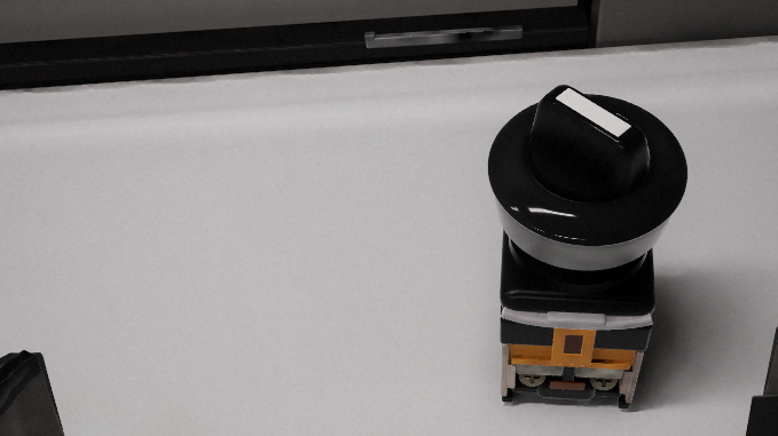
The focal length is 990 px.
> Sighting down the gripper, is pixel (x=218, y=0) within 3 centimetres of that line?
Nope.
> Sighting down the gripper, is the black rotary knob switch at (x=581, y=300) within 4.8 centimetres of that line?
Yep.
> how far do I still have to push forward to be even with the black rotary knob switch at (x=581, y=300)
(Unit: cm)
5.8 centimetres.
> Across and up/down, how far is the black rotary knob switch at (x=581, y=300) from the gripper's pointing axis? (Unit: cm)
Right by 3.1 centimetres; down by 2.0 centimetres.
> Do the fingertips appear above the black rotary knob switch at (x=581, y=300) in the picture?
Nope.
